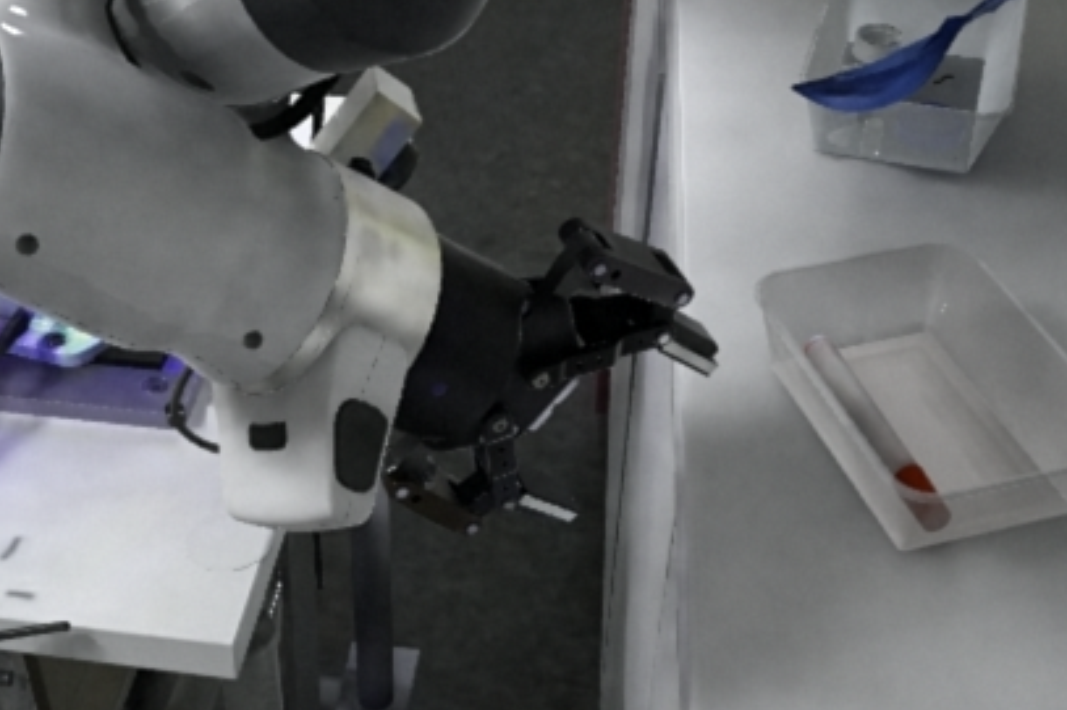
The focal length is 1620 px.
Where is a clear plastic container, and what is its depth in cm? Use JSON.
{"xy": [937, 328], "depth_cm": 82.8}
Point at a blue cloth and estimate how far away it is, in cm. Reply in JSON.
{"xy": [834, 95], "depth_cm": 90.0}
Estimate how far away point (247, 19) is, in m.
0.489
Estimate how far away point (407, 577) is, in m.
1.968
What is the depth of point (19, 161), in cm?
47.2
